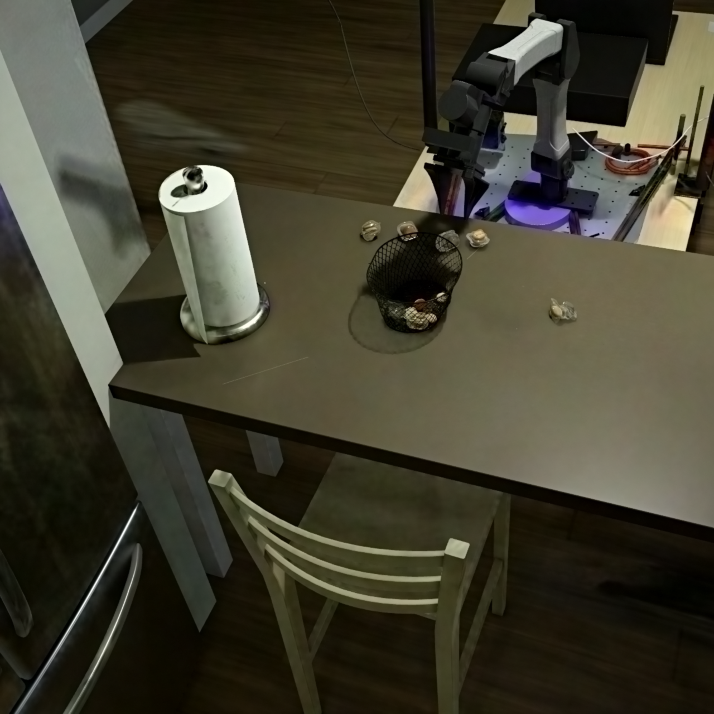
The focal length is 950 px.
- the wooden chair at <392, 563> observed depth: 1.48 m
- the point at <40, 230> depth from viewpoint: 1.53 m
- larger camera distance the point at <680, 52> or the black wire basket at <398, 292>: the point at <680, 52>
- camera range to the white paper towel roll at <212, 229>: 1.68 m
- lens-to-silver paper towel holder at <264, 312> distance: 1.87 m
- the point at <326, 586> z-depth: 1.66 m
